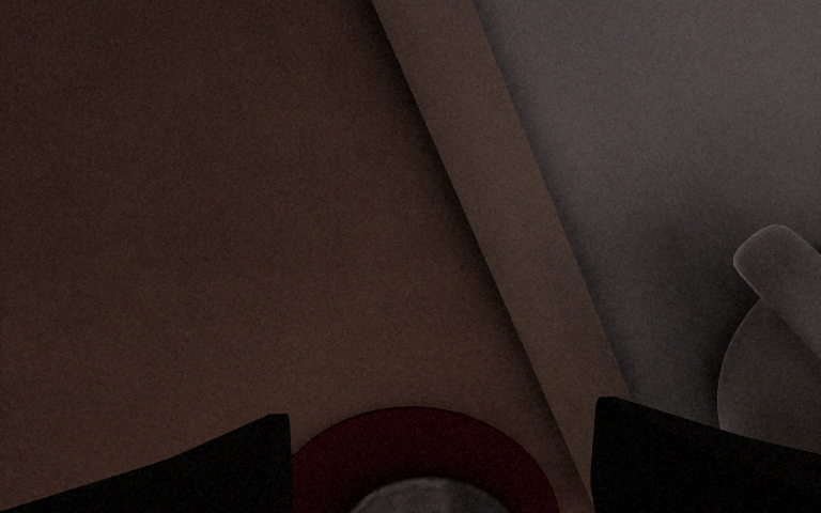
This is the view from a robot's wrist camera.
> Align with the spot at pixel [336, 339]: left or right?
Left
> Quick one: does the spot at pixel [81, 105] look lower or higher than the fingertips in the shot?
Higher
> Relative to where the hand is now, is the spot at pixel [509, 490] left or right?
Right
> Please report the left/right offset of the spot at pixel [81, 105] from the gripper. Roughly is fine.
9 cm left
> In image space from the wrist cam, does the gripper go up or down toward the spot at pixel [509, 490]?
Down
